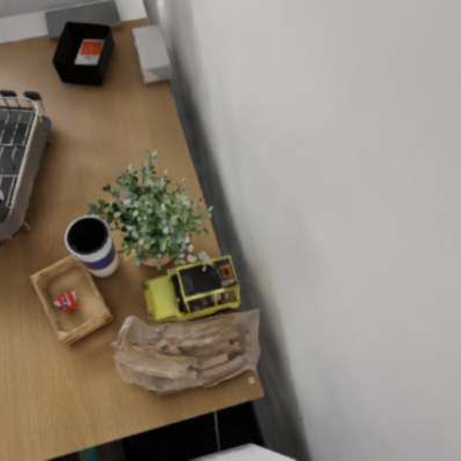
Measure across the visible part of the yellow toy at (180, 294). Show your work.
Actual size ~ 19.9 cm
Edge pixels: (146, 303), (238, 281)
Size in the image = sqrt((238 - 146)**2 + (303 - 281)**2) = 95 px
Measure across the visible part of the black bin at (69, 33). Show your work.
Actual size ~ 18.5 cm
Edge pixels: (74, 84), (92, 24)
Size in the image = sqrt((92 - 74)**2 + (84 - 24)**2) = 63 px
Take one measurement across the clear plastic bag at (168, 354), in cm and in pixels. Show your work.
Actual size ~ 29.4 cm
Edge pixels: (113, 358), (260, 348)
Size in the image = sqrt((260 - 113)**2 + (358 - 348)**2) = 147 px
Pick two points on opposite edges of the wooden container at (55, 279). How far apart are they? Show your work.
Actual size ~ 16.5 cm
Edge pixels: (52, 265), (88, 332)
Size in the image = sqrt((88 - 52)**2 + (332 - 265)**2) = 76 px
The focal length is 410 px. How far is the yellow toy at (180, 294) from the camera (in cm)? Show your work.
Depth = focal length * actual size / size in the image = 410 * 19.9 / 95 = 85.9 cm
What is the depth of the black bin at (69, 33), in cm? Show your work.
Depth = focal length * actual size / size in the image = 410 * 18.5 / 63 = 120.4 cm
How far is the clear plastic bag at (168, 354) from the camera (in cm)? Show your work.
Depth = focal length * actual size / size in the image = 410 * 29.4 / 147 = 82.0 cm
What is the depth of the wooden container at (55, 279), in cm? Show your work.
Depth = focal length * actual size / size in the image = 410 * 16.5 / 76 = 89.0 cm
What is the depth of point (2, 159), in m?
1.026
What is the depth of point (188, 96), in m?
1.272
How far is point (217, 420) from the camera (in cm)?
149.4
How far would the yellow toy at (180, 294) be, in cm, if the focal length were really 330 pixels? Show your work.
Depth = focal length * actual size / size in the image = 330 * 19.9 / 95 = 69.1 cm
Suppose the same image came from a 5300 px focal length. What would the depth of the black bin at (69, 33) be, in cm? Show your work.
Depth = focal length * actual size / size in the image = 5300 * 18.5 / 63 = 1556.3 cm
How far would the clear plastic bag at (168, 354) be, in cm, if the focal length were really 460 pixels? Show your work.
Depth = focal length * actual size / size in the image = 460 * 29.4 / 147 = 92.0 cm
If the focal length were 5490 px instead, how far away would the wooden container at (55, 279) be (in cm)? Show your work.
Depth = focal length * actual size / size in the image = 5490 * 16.5 / 76 = 1191.9 cm
